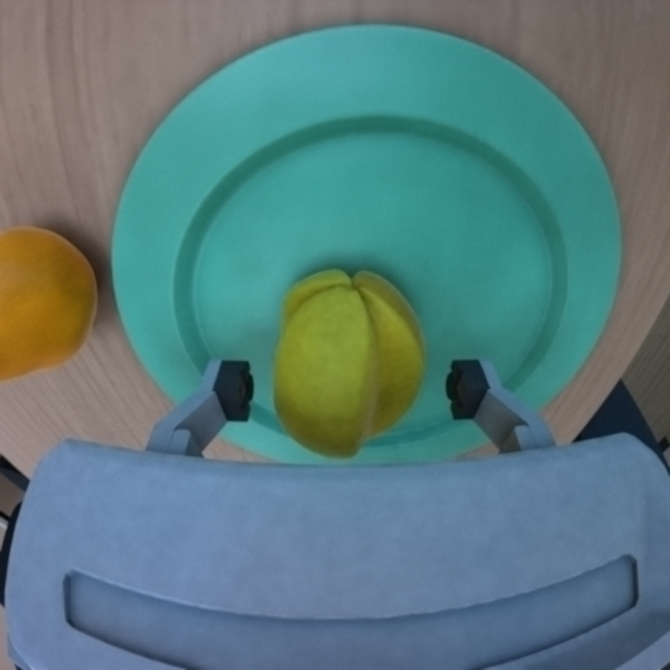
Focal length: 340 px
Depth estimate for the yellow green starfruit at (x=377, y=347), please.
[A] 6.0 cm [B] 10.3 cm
[B] 10.3 cm

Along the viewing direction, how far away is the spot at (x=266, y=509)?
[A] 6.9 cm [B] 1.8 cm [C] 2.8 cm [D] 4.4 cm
[A] 6.9 cm

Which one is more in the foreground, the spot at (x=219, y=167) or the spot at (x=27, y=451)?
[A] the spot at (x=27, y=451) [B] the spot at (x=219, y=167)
[B] the spot at (x=219, y=167)

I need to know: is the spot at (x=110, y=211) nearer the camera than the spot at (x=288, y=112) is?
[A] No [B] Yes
[A] No

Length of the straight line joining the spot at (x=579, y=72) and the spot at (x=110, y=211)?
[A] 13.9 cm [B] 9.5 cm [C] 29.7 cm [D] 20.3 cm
[D] 20.3 cm

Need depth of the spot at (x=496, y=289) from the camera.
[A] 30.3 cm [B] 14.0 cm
[B] 14.0 cm

